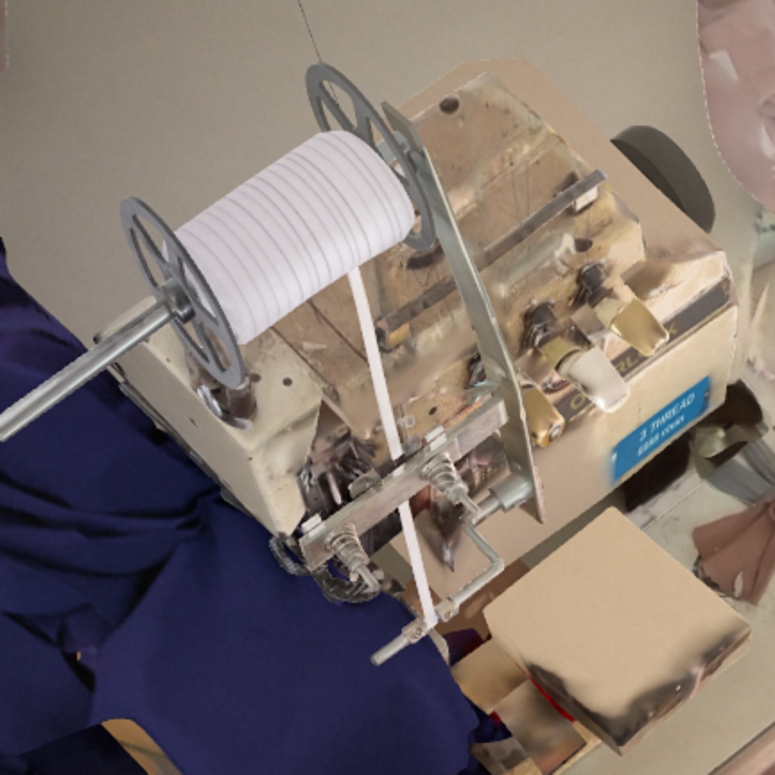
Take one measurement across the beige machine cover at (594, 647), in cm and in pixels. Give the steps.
True span ≈ 10.5 cm
Opposite edges: (505, 724), (686, 569)
Span in pixels = √((686 - 505)² + (724 - 569)²) = 238 px
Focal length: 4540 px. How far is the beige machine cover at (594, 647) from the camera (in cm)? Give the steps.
Depth = focal length · true span / span in pixels = 4540 · 10.5 / 238 = 200.3 cm
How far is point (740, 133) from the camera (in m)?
2.13
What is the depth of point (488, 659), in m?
2.01
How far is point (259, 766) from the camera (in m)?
1.90
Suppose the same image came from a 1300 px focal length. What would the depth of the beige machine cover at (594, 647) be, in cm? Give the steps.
Depth = focal length · true span / span in pixels = 1300 · 10.5 / 238 = 57.4 cm
